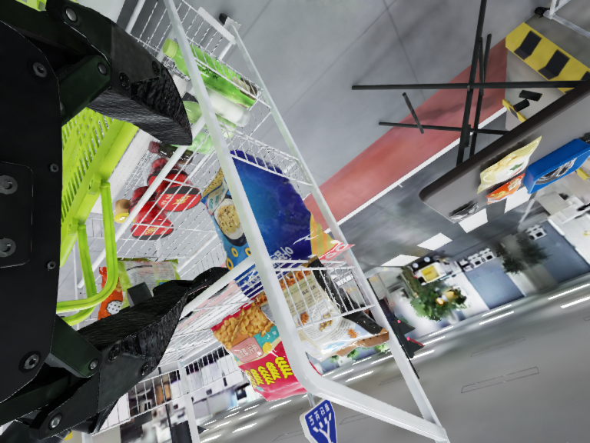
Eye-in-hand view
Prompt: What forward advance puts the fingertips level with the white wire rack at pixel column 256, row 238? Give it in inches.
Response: 5.4

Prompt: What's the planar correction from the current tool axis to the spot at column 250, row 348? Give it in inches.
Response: 2.1 left, 10.2 down

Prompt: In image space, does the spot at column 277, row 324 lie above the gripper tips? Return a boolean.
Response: False

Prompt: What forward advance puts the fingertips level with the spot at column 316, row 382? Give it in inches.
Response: 3.3

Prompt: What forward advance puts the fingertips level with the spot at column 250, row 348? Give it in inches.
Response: 13.0

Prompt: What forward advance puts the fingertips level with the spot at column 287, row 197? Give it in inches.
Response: 12.2

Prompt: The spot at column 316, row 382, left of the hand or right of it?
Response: right

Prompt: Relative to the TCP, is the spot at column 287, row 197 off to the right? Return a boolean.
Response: True

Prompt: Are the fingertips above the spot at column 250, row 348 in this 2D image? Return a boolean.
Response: True

